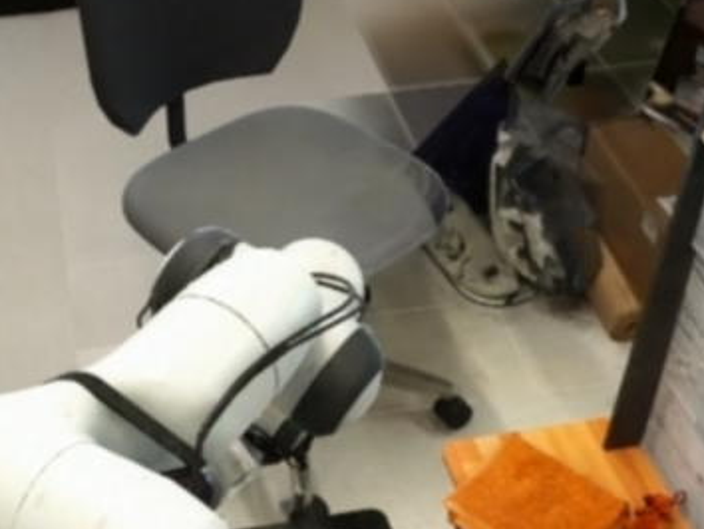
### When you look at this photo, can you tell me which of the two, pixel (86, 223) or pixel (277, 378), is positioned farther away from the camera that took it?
Pixel (86, 223).

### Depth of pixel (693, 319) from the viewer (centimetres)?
156 centimeters.

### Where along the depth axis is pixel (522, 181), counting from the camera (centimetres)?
311 centimeters.

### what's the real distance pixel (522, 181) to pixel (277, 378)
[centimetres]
219 centimeters.

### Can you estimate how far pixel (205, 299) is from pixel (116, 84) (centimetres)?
129 centimeters.

